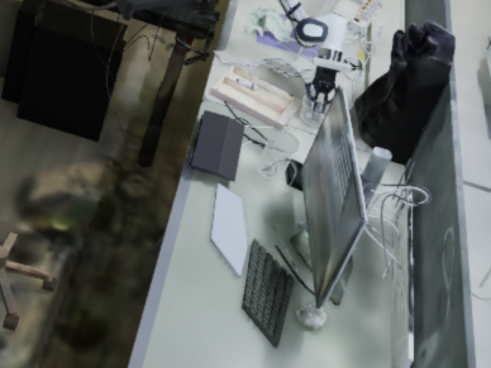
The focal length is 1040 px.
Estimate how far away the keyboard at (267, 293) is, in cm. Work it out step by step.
Real size ≈ 13.7 cm
Edge pixels: (244, 290), (290, 297)
Apparent size = √((290 - 244)² + (297 - 290)²) = 47 px
Depth = focal length × real size / apparent size = 1040 × 13.7 / 47 = 303.1 cm
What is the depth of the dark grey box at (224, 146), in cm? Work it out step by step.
Real size ≈ 14.8 cm
Edge pixels: (197, 140), (240, 151)
Apparent size = √((240 - 197)² + (151 - 140)²) = 44 px
Depth = focal length × real size / apparent size = 1040 × 14.8 / 44 = 349.8 cm
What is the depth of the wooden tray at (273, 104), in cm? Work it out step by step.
Real size ≈ 29.5 cm
Edge pixels: (220, 78), (292, 116)
Apparent size = √((292 - 220)² + (116 - 78)²) = 81 px
Depth = focal length × real size / apparent size = 1040 × 29.5 / 81 = 378.8 cm
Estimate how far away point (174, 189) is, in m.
4.36
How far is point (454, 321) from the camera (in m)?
2.69
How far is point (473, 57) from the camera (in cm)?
451.4
